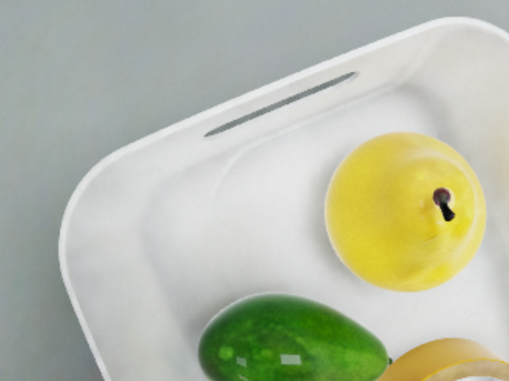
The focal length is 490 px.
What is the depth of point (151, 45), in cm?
25.8
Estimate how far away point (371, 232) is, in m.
0.20
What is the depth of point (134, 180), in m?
0.21
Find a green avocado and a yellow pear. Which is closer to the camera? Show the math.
Green avocado: pixel (269, 357), depth ~ 20.2 cm
Yellow pear: pixel (411, 191), depth ~ 17.1 cm
Compare the depths: 17.1 < 20.2
Answer: yellow pear
